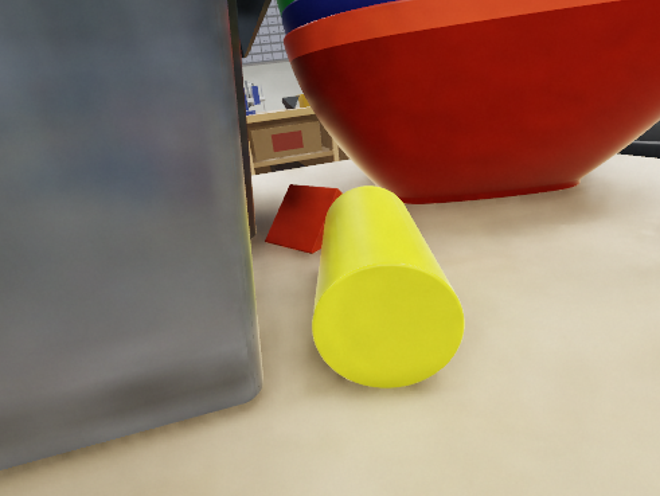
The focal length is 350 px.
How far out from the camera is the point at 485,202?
18.3 centimetres

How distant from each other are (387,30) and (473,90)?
3.9 centimetres

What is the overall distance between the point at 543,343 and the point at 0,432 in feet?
0.362

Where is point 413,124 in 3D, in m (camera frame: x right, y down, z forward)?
(0.033, -0.050, 0.144)

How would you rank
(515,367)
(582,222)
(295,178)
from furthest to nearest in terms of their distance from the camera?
1. (295,178)
2. (582,222)
3. (515,367)

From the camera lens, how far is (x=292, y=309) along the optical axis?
108 millimetres

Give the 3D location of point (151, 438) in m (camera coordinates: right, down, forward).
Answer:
(-0.036, 0.038, 0.070)

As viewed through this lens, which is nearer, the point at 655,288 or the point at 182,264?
the point at 182,264

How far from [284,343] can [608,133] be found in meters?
0.159

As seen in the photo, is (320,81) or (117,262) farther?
(320,81)

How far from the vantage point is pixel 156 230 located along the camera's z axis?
54mm

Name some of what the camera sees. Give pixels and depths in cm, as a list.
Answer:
- yellow cylinder (378, 289): 6.6 cm

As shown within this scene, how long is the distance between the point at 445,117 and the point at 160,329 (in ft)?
0.418

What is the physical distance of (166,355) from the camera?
0.063 m

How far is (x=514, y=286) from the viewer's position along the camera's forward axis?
108 mm

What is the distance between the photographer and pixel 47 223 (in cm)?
4.9

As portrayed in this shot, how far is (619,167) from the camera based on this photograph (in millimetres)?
215

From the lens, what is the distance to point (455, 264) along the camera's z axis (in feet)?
0.410
